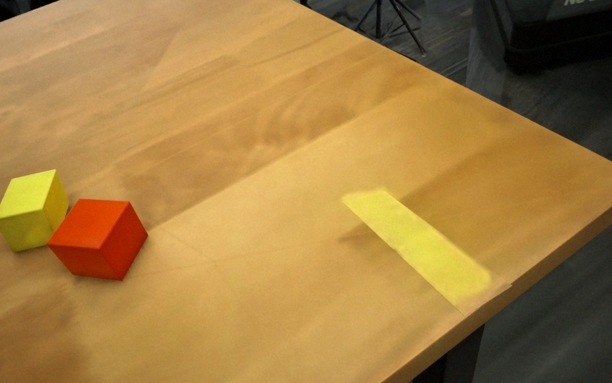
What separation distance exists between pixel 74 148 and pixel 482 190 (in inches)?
11.04

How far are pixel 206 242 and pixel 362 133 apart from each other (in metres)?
0.121

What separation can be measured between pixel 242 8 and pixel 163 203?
267 millimetres

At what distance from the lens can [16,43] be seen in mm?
501

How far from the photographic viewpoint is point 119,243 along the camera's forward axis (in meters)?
0.242

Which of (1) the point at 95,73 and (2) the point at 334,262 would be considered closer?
(2) the point at 334,262

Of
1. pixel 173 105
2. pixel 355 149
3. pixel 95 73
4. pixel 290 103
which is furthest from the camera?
pixel 95 73

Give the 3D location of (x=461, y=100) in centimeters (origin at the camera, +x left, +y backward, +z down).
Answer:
(-10.3, -31.0, -6.0)

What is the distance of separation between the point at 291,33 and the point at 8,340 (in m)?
0.312

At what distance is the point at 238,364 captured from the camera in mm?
205

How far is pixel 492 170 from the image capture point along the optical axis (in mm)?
262

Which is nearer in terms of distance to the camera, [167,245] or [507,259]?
[507,259]

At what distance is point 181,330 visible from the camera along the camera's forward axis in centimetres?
22.1

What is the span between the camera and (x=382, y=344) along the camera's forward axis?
0.658ft

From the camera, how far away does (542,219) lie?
0.233 meters

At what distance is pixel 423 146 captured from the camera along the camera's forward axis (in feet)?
0.934

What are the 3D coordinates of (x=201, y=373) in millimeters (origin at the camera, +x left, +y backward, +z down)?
(46, -204, 79)
